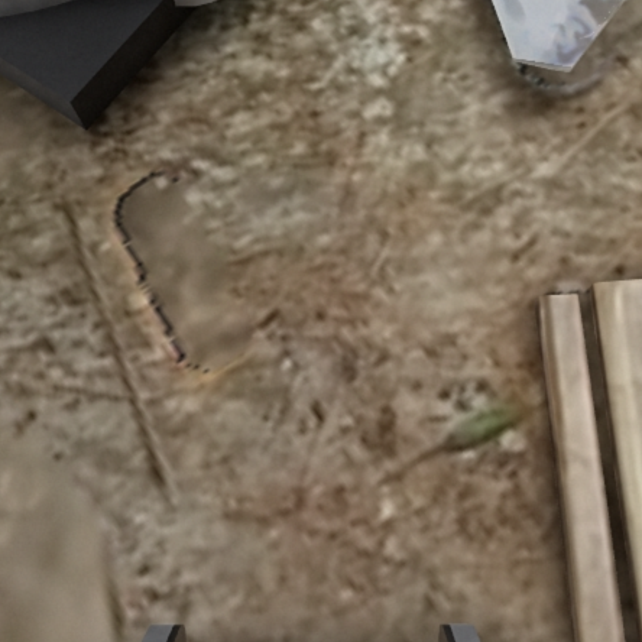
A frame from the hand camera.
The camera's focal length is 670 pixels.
Input: Depth reading at the wooden slat @ (x=595, y=535)?
(1) 6.3 in (2) 13.3 in
Output: (1) 6.3 in
Input: Which is nearest the camera out of point (x=532, y=90) and point (x=407, y=521)?
(1) point (x=532, y=90) (2) point (x=407, y=521)
Output: (2) point (x=407, y=521)
Input: Which is the more distant of point (x=493, y=25) and point (x=327, y=483)?
(1) point (x=327, y=483) (2) point (x=493, y=25)
Output: (2) point (x=493, y=25)
Input: Which is nearer to the camera, would you say: point (x=542, y=104) or point (x=252, y=404)?
(1) point (x=252, y=404) (2) point (x=542, y=104)
Output: (1) point (x=252, y=404)
Input: Estimate how far from the lens point (x=279, y=474) is.
(1) 6.8 in (2) 4.8 in
Output: (1) 6.8 in
